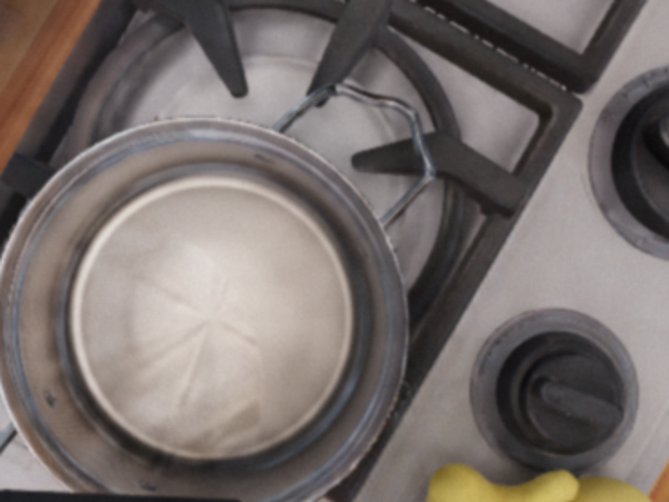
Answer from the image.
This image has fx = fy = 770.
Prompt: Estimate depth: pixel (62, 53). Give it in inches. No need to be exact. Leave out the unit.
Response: 9

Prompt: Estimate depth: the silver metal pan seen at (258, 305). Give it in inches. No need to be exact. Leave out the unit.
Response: 8

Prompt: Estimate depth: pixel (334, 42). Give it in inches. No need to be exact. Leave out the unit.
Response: 8

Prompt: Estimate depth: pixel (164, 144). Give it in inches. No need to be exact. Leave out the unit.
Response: 7

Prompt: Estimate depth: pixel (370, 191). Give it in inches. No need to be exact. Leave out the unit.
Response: 9

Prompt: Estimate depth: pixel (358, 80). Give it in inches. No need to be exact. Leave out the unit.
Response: 9

